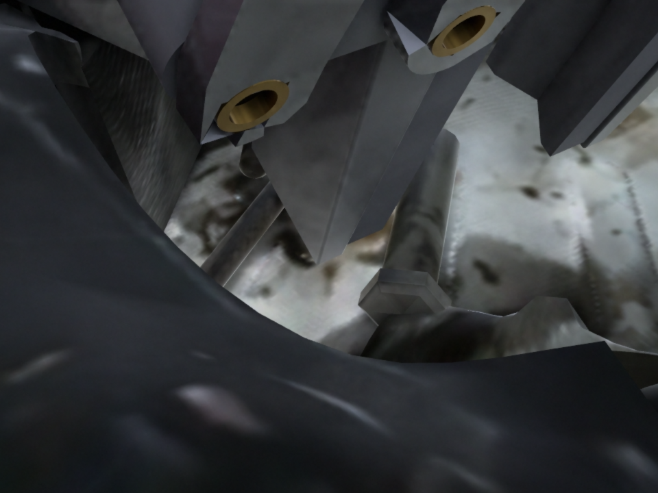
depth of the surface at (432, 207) The camera is 5.6 inches from the surface at (432, 207).
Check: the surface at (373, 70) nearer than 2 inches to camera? No.
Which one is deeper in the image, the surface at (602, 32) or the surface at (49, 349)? The surface at (602, 32) is more distant.
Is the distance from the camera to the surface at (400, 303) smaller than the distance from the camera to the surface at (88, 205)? No.
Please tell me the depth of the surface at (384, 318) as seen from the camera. Depth: 5.2 inches.
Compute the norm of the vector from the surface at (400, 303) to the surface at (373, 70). I get 2.2 inches.
